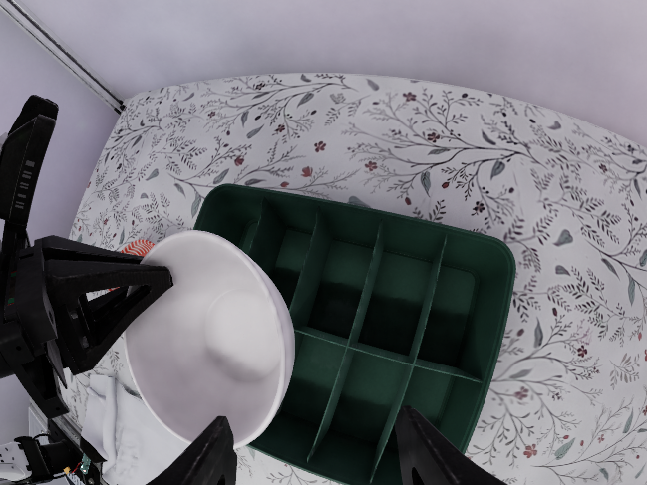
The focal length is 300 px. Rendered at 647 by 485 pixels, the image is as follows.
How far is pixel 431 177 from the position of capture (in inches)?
13.43

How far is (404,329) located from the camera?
0.300m

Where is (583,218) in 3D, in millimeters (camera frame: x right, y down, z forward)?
(326, -33, 281)

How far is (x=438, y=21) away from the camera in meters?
0.281

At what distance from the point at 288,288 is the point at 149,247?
200 mm

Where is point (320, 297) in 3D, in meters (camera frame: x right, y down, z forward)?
(-0.003, 0.060, 0.329)

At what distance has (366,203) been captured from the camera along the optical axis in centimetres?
35.0

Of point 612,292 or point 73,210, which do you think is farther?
point 73,210

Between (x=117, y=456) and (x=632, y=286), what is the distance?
790 mm

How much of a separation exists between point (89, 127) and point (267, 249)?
602 mm

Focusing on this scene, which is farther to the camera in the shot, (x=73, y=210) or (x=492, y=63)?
(x=73, y=210)

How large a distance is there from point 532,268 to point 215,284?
322 mm

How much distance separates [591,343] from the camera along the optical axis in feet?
0.794

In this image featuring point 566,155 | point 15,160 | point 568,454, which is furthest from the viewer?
point 566,155

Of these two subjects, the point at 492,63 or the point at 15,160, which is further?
the point at 492,63

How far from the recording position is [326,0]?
11.55 inches

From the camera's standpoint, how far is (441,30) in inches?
11.52

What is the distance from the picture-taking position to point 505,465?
0.229 m

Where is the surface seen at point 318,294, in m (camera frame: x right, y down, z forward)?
(-0.005, 0.057, 0.331)

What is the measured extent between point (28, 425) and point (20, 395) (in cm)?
9.6

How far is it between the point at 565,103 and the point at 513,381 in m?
0.383

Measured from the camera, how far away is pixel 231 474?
7.4 cm

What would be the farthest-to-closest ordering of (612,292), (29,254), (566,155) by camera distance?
(566,155)
(612,292)
(29,254)
